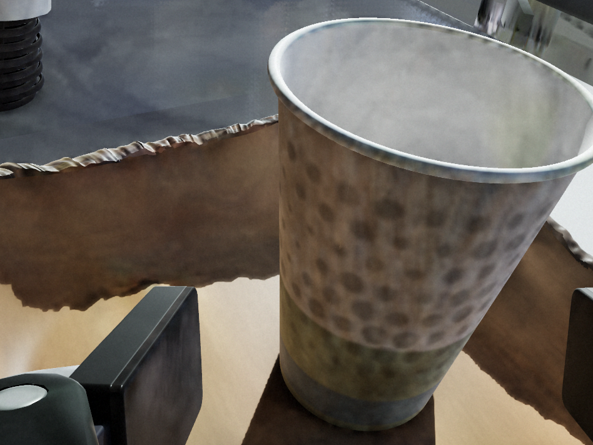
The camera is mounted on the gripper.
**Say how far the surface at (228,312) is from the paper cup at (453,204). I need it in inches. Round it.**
5 in

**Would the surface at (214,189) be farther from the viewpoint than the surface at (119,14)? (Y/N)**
N

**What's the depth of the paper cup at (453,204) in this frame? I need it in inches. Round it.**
5 in

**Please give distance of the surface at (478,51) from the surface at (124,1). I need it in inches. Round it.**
17 in

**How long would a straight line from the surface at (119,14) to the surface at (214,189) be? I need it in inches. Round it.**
13 in

